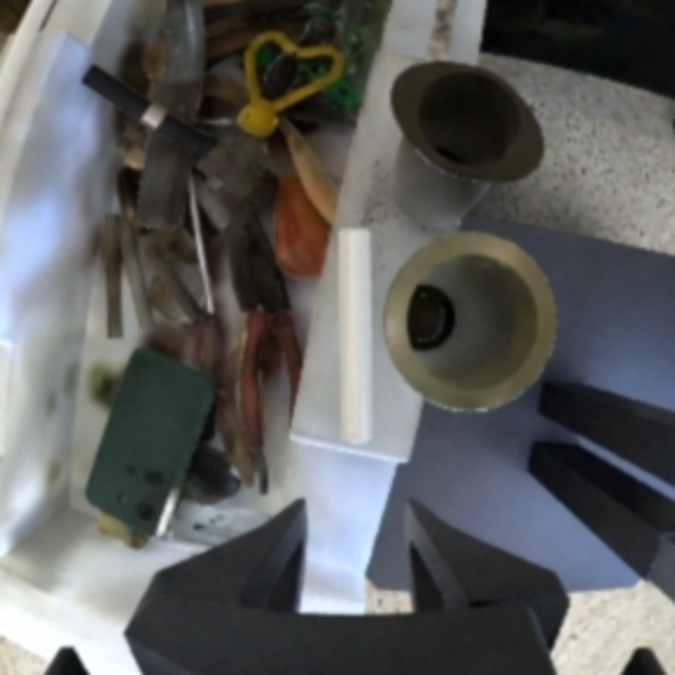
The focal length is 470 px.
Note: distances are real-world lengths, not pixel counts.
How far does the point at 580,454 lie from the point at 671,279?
0.34m

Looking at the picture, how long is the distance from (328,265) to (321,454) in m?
0.12

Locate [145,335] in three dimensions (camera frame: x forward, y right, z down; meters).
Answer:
(0.412, -0.176, -0.001)

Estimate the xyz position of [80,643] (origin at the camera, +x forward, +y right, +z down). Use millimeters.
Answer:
(283, -203, 243)

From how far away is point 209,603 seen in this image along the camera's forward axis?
0.234 feet

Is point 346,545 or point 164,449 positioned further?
point 164,449

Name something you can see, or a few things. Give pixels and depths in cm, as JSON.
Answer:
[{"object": "green phone", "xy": [136, 461], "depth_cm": 37.6}, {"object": "olive sleeve", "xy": [515, 295], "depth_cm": 14.7}]

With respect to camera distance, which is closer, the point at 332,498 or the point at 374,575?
the point at 332,498

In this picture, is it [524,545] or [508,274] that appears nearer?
[508,274]

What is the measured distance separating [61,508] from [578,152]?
1.09 metres

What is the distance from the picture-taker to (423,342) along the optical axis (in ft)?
0.82

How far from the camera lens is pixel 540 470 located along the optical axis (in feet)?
2.04

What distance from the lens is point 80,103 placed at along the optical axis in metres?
0.31

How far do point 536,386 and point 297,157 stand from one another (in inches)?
19.60

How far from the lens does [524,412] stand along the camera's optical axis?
67.1 centimetres

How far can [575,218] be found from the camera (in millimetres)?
888

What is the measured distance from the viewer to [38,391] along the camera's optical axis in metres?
0.35

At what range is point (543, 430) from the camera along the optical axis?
0.67 meters
